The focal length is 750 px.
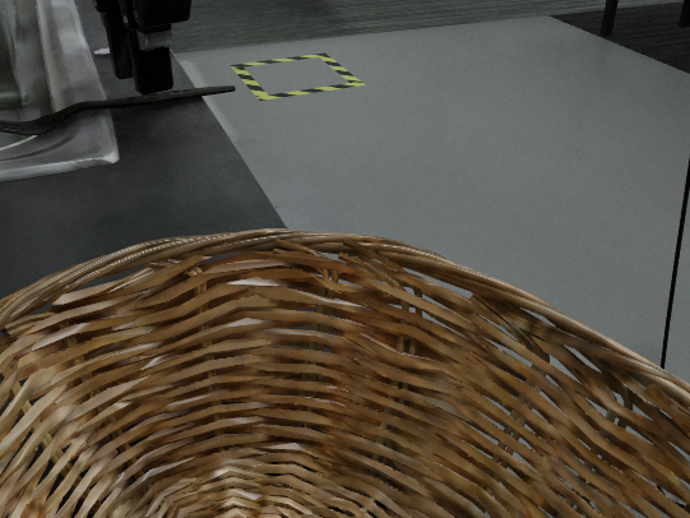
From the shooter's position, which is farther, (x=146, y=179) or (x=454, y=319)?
(x=146, y=179)

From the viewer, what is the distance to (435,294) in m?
0.20

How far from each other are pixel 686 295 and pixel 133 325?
1849 millimetres

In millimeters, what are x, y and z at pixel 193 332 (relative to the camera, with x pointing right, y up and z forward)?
(-44, -21, 215)

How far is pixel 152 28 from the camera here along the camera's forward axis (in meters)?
0.41

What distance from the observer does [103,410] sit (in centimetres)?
19.9

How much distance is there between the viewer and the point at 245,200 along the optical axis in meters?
0.36

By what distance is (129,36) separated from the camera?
420 mm

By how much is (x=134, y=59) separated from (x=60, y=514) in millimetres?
304

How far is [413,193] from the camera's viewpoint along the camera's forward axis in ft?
7.50

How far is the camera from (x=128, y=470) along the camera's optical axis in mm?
199

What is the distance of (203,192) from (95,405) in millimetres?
183

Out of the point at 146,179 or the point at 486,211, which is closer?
the point at 146,179

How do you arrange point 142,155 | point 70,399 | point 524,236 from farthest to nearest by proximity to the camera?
point 524,236 > point 142,155 > point 70,399

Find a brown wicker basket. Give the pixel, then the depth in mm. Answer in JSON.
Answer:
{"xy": [199, 345], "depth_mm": 215}

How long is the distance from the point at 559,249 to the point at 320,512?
6.249ft

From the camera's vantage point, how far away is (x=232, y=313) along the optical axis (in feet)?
0.70

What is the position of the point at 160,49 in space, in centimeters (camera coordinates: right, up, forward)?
(-10.7, 12.2, 43.7)
